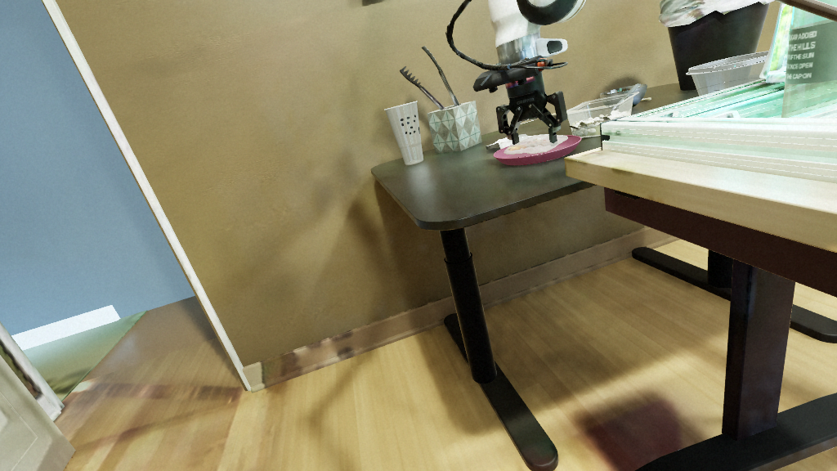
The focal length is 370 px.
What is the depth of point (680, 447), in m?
0.849
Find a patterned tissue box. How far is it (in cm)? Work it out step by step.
Position in the image: (453, 120)
Opposite edges: (430, 133), (478, 123)
Size in pixels = sqrt((478 - 430)**2 + (133 - 123)**2) = 49 px
True size ~ 15.5 cm
Depth = focal length * true size / size in pixels = 370 * 15.5 / 49 = 117.0 cm
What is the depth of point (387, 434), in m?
1.079
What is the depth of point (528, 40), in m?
0.699
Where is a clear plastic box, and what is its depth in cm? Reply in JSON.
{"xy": [589, 112], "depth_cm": 84.0}
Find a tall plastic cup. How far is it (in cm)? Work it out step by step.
Position in the image: (408, 123)
Opposite edges: (400, 104), (416, 163)
Size in pixels = sqrt((416 - 400)**2 + (163 - 104)**2) = 61 px
True size ~ 17.1 cm
Depth = focal length * true size / size in pixels = 370 * 17.1 / 61 = 103.7 cm
